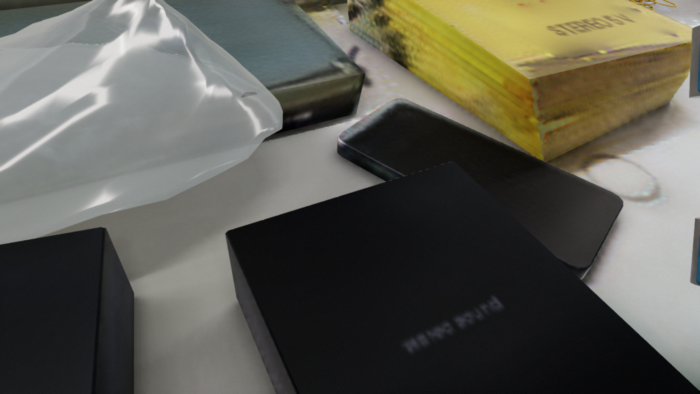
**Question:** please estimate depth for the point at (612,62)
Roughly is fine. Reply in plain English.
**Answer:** Depth: 30 cm.

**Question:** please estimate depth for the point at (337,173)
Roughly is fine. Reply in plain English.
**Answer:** Depth: 31 cm.

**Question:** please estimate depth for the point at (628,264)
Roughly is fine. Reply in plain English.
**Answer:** Depth: 26 cm.

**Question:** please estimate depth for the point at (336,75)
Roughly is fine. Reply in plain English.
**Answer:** Depth: 34 cm.

